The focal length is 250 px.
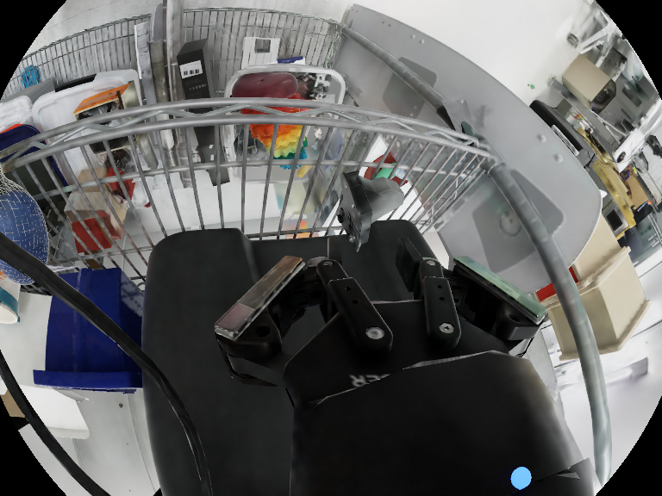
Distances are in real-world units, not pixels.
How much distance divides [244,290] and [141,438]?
122.9 cm

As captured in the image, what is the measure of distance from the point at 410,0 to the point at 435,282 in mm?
995

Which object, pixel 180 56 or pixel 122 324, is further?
pixel 180 56

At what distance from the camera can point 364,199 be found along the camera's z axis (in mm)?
199

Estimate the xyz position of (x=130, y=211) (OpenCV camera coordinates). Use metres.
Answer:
(-1.030, -0.188, 0.986)

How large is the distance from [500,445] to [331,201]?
715 millimetres

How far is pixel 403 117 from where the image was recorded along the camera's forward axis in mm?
197

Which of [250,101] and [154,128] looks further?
[250,101]

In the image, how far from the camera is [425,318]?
0.297 ft

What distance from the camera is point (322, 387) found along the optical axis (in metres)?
0.064

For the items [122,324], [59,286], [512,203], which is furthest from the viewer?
[512,203]

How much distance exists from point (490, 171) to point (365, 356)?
29.4 centimetres

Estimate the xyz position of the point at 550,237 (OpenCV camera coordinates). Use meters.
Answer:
(0.243, -0.012, 0.202)

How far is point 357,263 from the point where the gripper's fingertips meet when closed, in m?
0.102

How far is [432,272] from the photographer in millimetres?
118

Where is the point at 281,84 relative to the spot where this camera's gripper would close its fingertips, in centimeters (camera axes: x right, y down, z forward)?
(-13.0, -34.5, 26.6)

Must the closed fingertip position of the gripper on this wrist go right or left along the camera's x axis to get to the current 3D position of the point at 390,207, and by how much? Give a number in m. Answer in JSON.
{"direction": "right", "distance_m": 0.035}

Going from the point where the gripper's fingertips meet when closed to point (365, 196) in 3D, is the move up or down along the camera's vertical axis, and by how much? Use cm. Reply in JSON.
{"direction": "up", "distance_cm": 4.3}

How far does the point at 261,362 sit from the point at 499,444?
0.076 metres

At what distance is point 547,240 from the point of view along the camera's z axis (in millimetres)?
201

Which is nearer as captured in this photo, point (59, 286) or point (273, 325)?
point (59, 286)

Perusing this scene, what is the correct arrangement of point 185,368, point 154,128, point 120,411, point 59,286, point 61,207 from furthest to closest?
1. point 120,411
2. point 61,207
3. point 185,368
4. point 154,128
5. point 59,286

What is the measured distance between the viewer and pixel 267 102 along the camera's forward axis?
150 mm

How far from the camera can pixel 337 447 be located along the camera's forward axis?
0.035m

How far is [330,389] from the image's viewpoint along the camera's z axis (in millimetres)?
63

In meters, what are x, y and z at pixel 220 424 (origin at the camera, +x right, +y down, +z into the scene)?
(-0.074, 0.118, 0.126)

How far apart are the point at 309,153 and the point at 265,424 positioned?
33.02 inches
